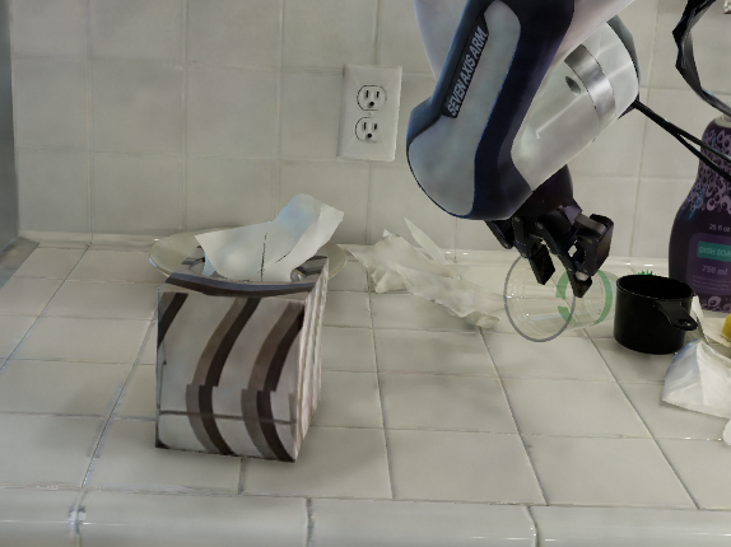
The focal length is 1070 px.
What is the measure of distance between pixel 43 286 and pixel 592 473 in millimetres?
630

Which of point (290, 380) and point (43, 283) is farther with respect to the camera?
point (43, 283)

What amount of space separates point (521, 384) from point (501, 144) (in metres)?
0.370

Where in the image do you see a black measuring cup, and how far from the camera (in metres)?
[641,327], 1.063 metres

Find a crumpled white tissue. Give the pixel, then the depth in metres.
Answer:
(687,383), 0.982 metres

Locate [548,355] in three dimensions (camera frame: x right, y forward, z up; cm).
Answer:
(17.9, 105.6, -8.0)

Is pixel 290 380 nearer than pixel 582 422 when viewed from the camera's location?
Yes

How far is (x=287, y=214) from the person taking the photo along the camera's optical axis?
829 mm

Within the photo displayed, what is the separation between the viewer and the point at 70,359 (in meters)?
0.981

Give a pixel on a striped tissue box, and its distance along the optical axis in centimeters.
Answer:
(233, 359), 79.5 centimeters

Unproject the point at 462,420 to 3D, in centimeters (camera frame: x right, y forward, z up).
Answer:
(8.2, 90.8, -12.3)

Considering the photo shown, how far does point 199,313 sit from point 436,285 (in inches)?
17.39

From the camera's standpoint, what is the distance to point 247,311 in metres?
0.784

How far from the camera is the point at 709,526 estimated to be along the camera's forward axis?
2.515 feet

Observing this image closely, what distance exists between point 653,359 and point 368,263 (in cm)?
33.3

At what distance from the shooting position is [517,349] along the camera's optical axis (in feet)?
3.500

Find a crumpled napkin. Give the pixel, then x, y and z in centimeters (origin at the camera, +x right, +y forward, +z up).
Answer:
[377,263], at (1.4, 121.7, 1.1)

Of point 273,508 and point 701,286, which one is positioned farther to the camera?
point 701,286

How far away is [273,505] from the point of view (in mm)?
761

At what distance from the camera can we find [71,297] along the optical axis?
3.720 feet

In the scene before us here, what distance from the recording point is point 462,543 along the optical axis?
0.746 meters

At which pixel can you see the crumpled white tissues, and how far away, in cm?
(456, 294), 117.9 cm
